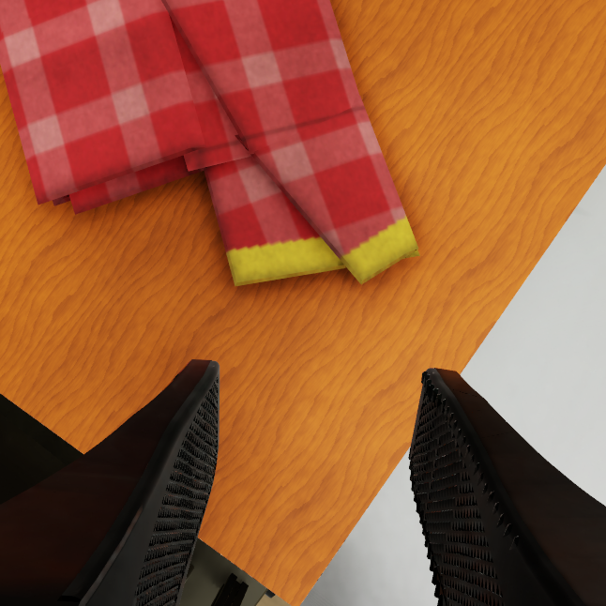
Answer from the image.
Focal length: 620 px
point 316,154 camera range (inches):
10
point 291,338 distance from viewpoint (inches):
11
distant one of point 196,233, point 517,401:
point 517,401
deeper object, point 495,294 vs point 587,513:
point 495,294
